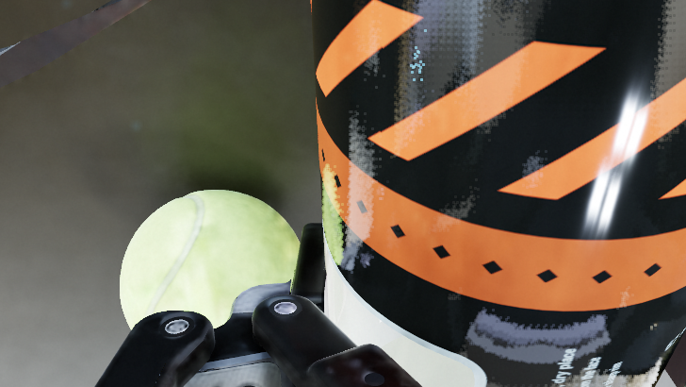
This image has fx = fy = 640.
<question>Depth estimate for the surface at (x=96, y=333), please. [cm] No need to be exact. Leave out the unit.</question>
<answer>35</answer>
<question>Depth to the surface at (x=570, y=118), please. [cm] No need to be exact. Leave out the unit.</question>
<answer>7</answer>
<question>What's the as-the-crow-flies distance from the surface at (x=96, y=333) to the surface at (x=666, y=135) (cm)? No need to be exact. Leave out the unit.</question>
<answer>34</answer>
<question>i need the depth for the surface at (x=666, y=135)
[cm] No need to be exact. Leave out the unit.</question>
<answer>7</answer>
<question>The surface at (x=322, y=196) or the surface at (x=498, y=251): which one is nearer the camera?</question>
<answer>surface at (x=498, y=251)</answer>
